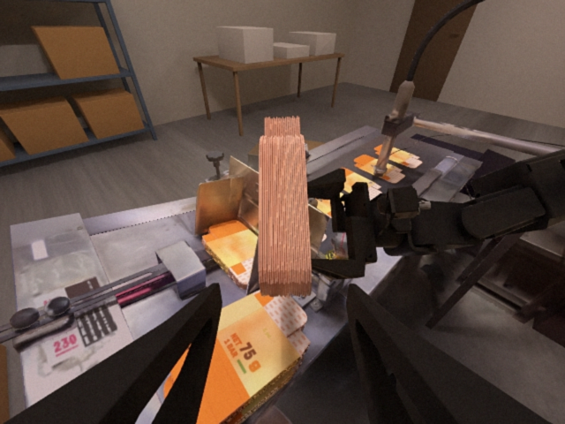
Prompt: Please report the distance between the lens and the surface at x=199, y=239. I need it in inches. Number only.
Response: 21.8

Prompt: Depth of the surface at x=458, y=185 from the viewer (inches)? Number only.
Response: 32.2

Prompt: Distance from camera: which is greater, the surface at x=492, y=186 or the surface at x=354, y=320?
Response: surface at x=492, y=186

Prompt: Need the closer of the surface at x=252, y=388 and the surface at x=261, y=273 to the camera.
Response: surface at x=261, y=273

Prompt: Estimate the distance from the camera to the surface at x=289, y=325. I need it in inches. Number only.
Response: 14.0

